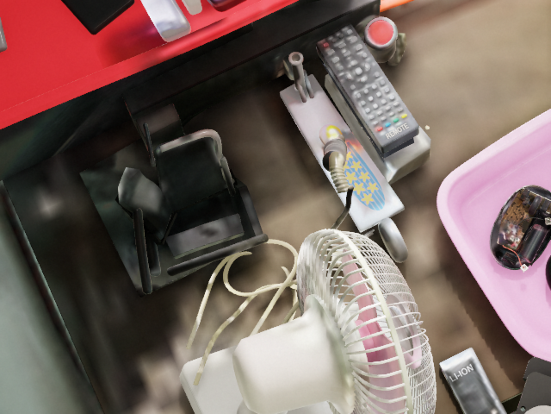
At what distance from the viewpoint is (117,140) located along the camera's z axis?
127.0 cm

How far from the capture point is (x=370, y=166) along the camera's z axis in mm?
1218

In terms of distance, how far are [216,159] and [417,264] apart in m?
0.227

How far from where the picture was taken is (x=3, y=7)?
113.1 centimetres

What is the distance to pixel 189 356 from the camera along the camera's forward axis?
3.952ft

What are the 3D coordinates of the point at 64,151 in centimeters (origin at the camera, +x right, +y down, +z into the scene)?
(-22.2, -5.8, 127.0)

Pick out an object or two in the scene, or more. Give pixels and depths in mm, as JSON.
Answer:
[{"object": "cream power cord", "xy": [215, 335], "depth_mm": 1178}, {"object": "remote control", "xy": [386, 133], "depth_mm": 1175}, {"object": "black phone rack", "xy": [216, 221], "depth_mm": 1207}, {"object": "white desk fan", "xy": [325, 343], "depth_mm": 974}]

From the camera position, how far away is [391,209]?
1.204m

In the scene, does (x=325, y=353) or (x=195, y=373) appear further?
(x=195, y=373)

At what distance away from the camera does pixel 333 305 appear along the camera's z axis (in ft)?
3.159

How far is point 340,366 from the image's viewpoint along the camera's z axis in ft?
3.175

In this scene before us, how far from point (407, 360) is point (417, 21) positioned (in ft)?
1.367

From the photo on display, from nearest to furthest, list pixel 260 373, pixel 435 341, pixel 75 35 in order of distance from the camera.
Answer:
1. pixel 260 373
2. pixel 75 35
3. pixel 435 341

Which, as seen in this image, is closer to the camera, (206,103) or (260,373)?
(260,373)

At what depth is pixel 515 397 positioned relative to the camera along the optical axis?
47.11 inches

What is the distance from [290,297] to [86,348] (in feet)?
0.692

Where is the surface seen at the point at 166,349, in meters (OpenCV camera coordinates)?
(-0.109, 0.142, 1.208)

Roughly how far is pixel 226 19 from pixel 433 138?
284 millimetres
